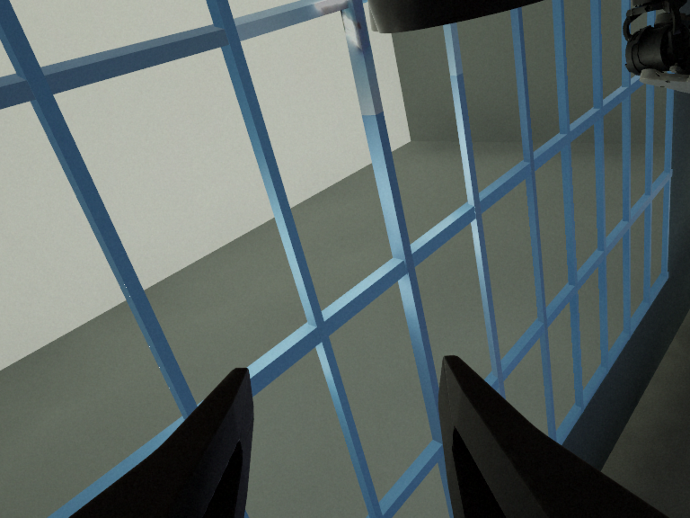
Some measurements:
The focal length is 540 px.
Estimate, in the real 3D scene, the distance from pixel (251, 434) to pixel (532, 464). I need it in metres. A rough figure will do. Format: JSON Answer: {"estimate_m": 0.06}
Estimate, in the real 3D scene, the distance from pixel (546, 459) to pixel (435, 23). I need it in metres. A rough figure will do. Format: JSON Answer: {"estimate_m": 0.29}
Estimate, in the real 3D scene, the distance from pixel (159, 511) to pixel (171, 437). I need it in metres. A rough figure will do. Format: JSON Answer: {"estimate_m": 0.02}
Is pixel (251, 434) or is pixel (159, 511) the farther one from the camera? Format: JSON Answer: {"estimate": "pixel (251, 434)"}
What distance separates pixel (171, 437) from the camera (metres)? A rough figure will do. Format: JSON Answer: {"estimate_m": 0.08}
